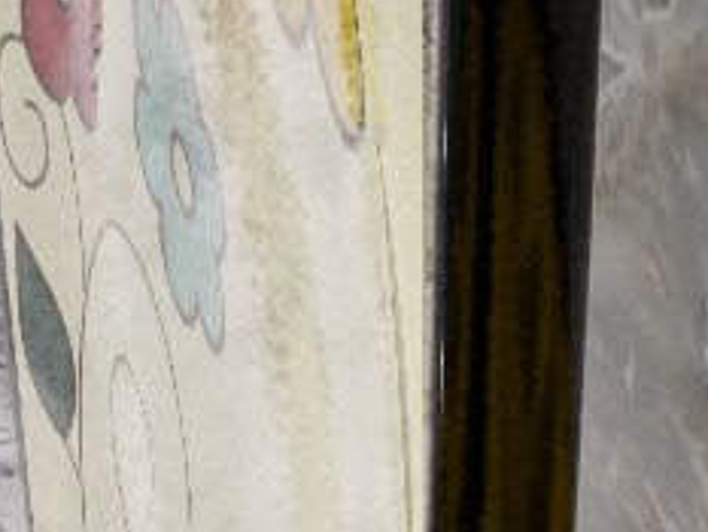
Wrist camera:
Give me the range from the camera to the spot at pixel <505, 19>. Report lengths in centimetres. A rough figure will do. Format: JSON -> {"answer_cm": 6}
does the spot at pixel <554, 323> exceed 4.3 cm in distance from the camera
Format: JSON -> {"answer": true}
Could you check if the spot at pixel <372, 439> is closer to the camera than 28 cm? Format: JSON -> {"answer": true}
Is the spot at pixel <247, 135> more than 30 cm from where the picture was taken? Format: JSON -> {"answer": false}
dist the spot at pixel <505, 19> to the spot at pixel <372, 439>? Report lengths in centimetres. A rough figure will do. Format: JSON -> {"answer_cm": 6}
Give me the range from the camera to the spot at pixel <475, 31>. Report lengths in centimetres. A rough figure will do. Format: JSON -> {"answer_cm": 6}
